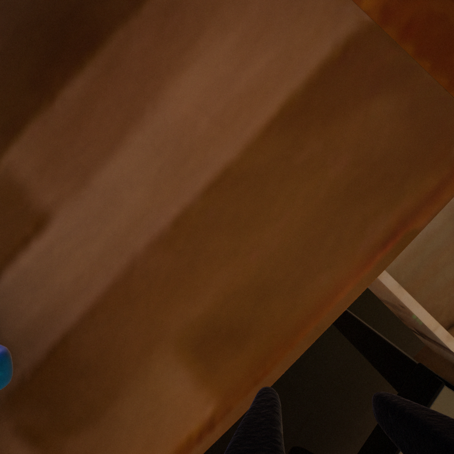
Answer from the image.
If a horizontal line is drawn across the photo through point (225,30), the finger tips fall below it.
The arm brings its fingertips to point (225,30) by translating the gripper 3.7 cm to the left, 17.7 cm up and 9.2 cm forward.
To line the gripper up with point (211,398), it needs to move 4.5 cm to the left.
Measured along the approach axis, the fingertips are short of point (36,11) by 9.4 cm.
